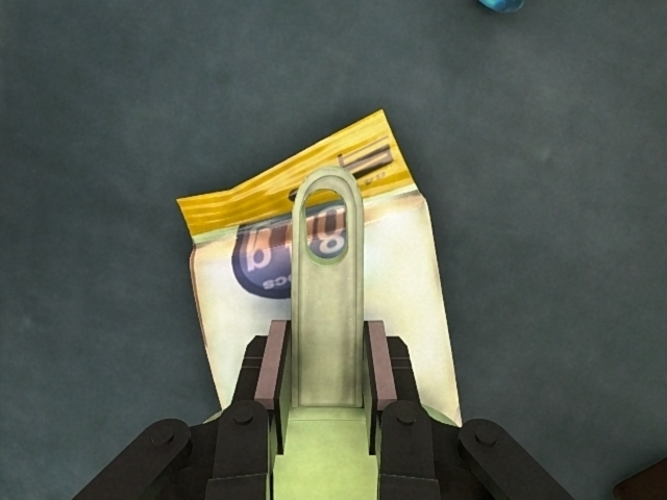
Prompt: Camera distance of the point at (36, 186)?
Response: 202 millimetres

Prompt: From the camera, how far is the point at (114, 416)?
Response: 228 millimetres

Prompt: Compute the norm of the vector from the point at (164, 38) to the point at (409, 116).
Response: 103 millimetres

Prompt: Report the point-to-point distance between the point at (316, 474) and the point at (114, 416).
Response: 122 millimetres

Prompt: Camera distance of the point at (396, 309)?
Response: 175 millimetres

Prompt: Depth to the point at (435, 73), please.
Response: 186 millimetres

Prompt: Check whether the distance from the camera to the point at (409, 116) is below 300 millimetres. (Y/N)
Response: Y

